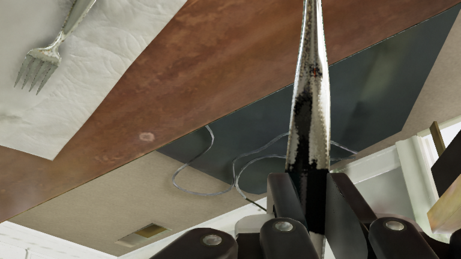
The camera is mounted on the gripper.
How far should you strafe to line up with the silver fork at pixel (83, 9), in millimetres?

left 115 millimetres

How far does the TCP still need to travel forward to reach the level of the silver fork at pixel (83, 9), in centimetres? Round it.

approx. 20 centimetres

